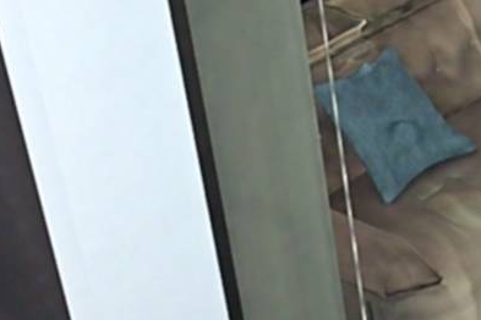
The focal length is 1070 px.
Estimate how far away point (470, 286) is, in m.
2.83
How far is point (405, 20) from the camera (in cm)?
371.2
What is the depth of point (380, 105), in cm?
328.0
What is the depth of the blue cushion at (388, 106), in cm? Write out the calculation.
Actual size ~ 37.9 cm
Opposite edges: (362, 64), (426, 167)
Apparent size = sqrt((426 - 362)**2 + (167 - 64)**2) = 121 px
Distance from the camera = focal length * actual size / apparent size = 1070 * 37.9 / 121 = 335.1 cm
